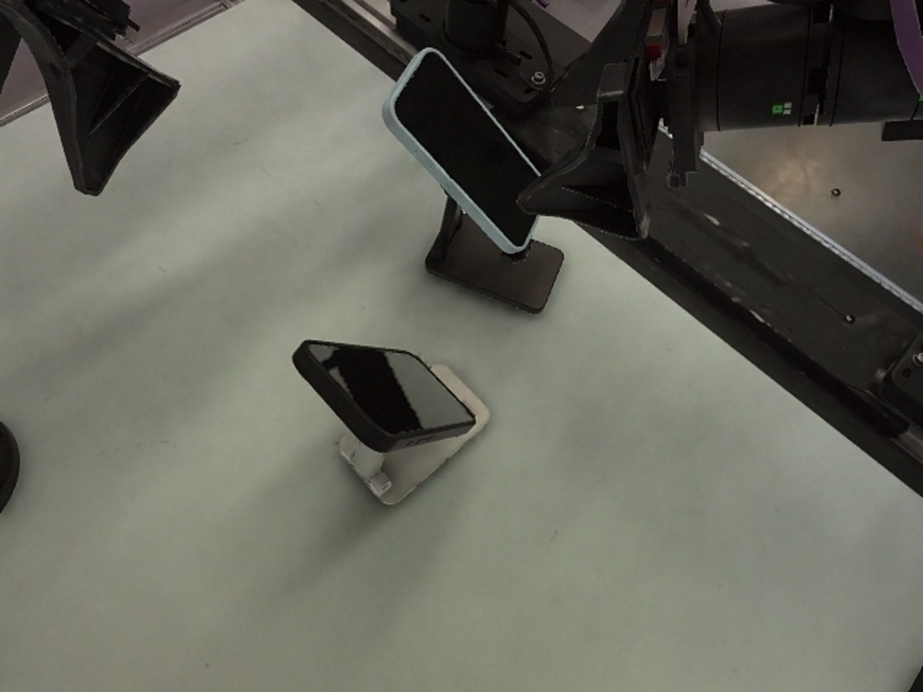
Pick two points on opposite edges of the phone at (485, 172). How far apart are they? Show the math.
Actual span ~ 15.3 cm
Endpoints: (401, 75), (534, 228)
Span in pixels = sqrt((534 - 401)**2 + (228 - 75)**2) = 203 px
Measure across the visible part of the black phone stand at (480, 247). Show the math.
Actual span ~ 11.3 cm
Endpoints: (440, 231), (556, 277)
Span in pixels = sqrt((556 - 440)**2 + (277 - 231)**2) = 125 px
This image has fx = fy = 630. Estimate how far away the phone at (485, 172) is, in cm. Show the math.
Depth = focal length * actual span / span in pixels = 630 * 15.3 / 203 = 47.5 cm
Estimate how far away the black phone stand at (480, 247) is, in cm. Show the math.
Depth = focal length * actual span / span in pixels = 630 * 11.3 / 125 = 57.0 cm
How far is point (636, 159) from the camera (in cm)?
29.7
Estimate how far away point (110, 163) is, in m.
0.354
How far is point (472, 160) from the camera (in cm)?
45.7
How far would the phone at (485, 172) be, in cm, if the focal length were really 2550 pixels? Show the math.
Depth = focal length * actual span / span in pixels = 2550 * 15.3 / 203 = 192.2 cm
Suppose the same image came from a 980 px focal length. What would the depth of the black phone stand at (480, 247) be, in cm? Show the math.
Depth = focal length * actual span / span in pixels = 980 * 11.3 / 125 = 88.6 cm
